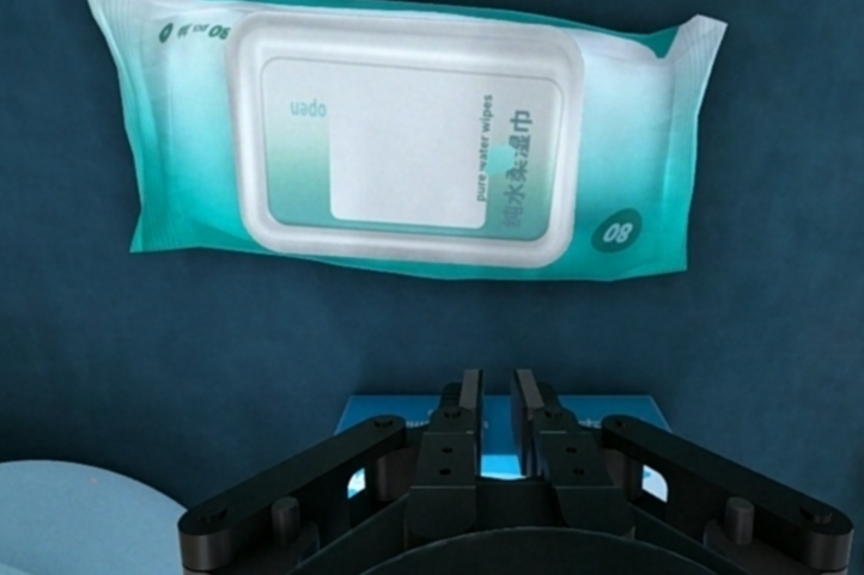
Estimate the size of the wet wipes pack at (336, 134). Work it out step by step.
Real size ≈ 20.0 cm
Endpoints: (124, 123), (696, 153)
Size in pixels = √((696 - 124)² + (153 - 123)²) = 573 px
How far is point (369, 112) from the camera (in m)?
0.15
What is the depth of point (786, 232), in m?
0.22
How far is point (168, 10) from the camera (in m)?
0.17
